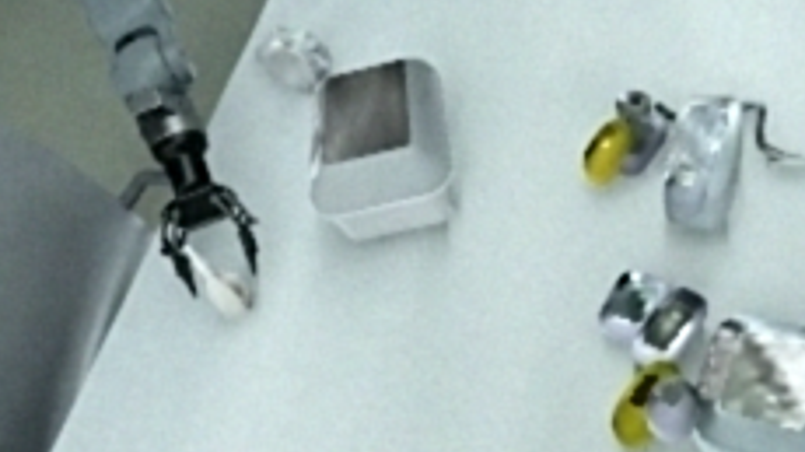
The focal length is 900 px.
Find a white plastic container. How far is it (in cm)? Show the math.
Location: (393, 120)
Edge pixels: (312, 150), (444, 119)
Size in the image = sqrt((444 - 312)^2 + (150 - 119)^2) = 136 px
Actual size: about 16.3 cm
Distance from the camera = focal length * actual size / size in the image = 900 * 16.3 / 136 = 107.9 cm
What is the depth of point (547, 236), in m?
1.087
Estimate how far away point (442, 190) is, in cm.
106.4
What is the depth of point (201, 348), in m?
1.113
